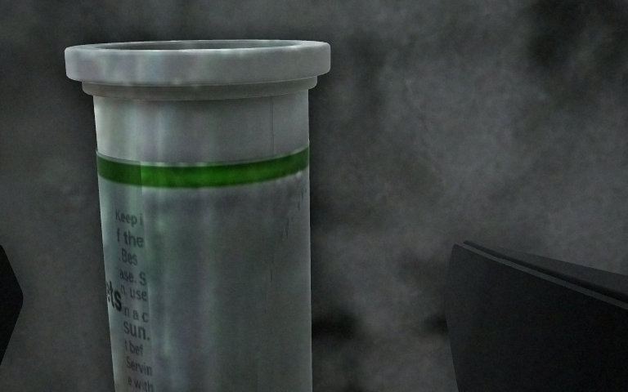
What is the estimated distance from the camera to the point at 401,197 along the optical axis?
11.8 centimetres

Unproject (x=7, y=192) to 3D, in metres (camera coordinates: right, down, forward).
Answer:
(-0.050, -0.001, 0.117)

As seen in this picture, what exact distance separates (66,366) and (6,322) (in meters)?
0.032

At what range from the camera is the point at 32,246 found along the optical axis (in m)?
0.119

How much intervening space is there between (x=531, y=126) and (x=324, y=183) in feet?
0.112

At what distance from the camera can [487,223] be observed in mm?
118

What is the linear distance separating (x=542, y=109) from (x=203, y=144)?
2.28 inches

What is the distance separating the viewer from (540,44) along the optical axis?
112 mm

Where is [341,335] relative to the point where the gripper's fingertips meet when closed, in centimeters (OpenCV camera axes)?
(1.6, 1.4, 2.6)

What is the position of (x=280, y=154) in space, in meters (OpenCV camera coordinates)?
(-0.004, -0.005, 0.090)

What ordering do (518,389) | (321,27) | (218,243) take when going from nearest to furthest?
(518,389) < (218,243) < (321,27)

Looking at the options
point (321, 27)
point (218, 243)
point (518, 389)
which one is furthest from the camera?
point (321, 27)

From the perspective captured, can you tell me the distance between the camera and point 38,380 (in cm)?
12.4

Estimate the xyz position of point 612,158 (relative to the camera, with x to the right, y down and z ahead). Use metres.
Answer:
(0.048, -0.006, 0.116)

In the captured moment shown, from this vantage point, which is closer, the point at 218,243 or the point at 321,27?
the point at 218,243

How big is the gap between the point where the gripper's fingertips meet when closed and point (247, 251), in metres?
0.008

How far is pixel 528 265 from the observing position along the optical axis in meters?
0.065

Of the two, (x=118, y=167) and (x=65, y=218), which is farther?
(x=65, y=218)

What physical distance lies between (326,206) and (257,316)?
0.031m

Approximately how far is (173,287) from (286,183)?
0.019m

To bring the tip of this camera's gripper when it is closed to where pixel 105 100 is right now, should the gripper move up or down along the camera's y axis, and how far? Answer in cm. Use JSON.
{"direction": "up", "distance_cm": 2.1}

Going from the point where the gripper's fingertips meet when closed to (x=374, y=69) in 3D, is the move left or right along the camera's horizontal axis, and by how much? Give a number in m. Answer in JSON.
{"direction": "right", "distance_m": 0.021}

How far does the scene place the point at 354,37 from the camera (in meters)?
0.112

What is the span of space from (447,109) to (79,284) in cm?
6.7

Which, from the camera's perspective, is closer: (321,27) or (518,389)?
(518,389)

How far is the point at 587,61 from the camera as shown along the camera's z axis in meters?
0.113

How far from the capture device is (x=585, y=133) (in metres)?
0.115
